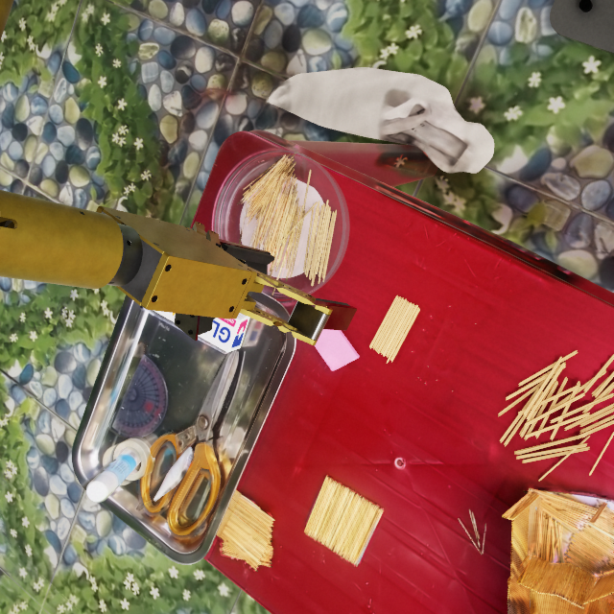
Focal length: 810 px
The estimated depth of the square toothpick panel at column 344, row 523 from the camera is 783 mm.
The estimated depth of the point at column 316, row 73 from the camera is 1292 mm.
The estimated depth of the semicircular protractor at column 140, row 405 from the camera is 898 mm.
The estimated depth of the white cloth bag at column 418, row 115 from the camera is 1164 mm.
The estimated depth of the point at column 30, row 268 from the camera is 477 mm.
